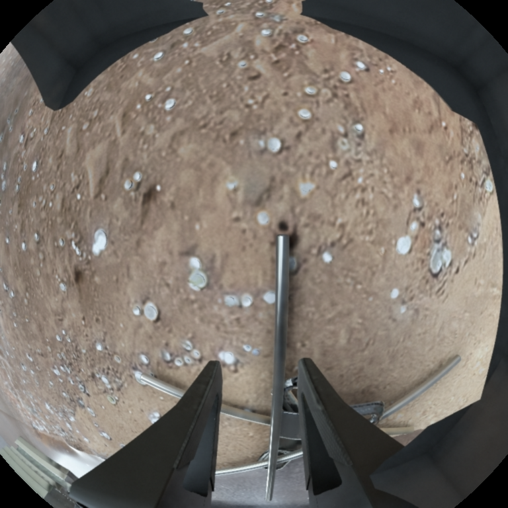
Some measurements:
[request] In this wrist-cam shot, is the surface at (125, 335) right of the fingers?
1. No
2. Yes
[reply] 1. No
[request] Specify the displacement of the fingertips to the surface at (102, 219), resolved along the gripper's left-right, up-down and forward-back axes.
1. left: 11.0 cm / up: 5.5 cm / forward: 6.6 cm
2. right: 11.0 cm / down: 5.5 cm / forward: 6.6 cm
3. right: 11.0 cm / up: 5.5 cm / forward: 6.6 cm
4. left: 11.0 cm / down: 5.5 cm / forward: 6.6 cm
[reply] 1. left: 11.0 cm / up: 5.5 cm / forward: 6.6 cm
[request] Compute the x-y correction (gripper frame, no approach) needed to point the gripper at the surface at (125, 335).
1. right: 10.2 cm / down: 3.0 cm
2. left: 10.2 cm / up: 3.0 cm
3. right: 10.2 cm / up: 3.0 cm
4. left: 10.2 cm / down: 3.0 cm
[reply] 4. left: 10.2 cm / down: 3.0 cm
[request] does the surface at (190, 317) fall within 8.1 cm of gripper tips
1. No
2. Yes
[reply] 2. Yes
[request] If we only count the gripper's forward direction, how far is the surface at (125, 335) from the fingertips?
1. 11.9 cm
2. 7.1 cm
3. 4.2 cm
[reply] 3. 4.2 cm
